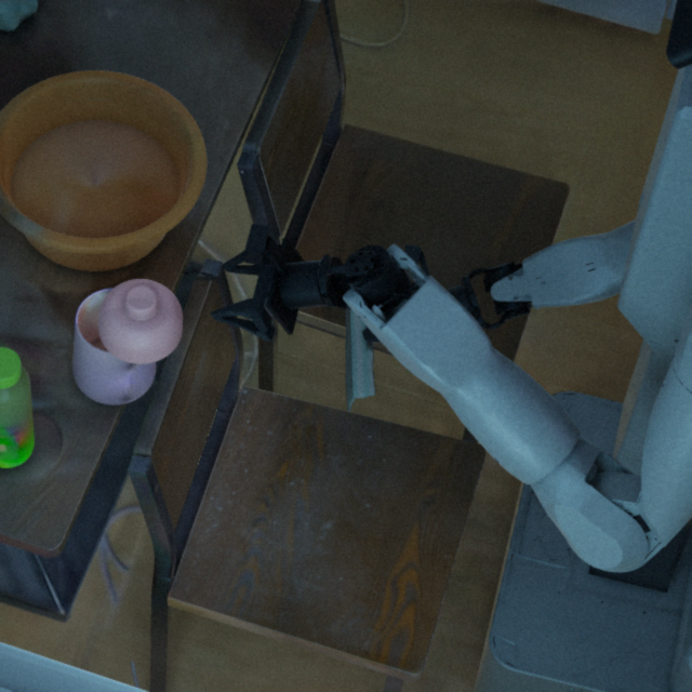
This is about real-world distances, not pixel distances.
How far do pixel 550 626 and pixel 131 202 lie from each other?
925mm

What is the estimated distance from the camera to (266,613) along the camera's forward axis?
3.71 meters

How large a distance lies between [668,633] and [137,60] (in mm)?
1159

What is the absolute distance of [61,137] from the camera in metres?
3.65

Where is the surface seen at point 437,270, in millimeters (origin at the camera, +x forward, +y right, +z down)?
(4044, 140, -115)

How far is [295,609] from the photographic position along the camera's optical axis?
12.210ft

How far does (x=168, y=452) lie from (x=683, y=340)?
0.80 metres

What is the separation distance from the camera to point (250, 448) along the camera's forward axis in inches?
151.73

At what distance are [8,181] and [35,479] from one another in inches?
17.05

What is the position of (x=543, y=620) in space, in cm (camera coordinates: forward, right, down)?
(395.2, 29.5, 41.0)

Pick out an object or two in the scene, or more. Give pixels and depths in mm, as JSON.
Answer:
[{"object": "orange container", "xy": [122, 131], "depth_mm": 3659}, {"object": "pink lid", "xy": [143, 333], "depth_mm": 3334}, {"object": "wooden chair", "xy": [311, 492], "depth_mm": 3822}]

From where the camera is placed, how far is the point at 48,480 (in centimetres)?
342.1

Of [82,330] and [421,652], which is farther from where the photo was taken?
[421,652]

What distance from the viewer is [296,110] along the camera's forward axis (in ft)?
12.70

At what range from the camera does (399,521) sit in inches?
149.90

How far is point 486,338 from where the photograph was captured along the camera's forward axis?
322.6cm

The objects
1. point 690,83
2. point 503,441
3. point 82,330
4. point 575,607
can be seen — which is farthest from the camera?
point 575,607
